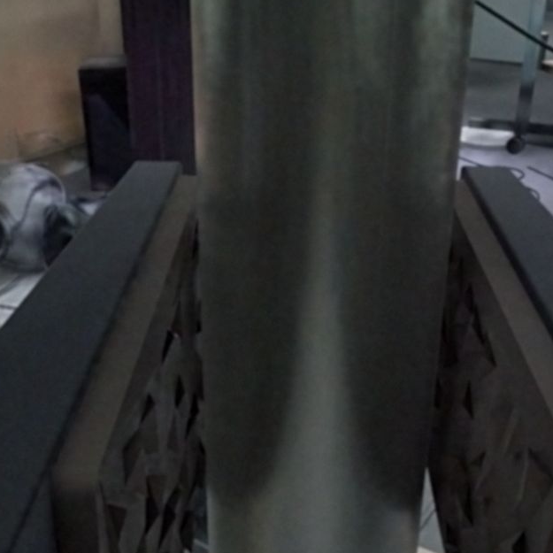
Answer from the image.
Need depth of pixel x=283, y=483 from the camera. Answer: Around 6.5 centimetres.
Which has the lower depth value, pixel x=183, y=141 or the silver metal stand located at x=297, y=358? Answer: I'd say the silver metal stand located at x=297, y=358.
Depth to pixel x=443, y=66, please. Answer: Depth: 5.5 centimetres.
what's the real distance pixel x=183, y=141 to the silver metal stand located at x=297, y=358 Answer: approx 119.9 centimetres
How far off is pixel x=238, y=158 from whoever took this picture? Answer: 5.6 centimetres from the camera.
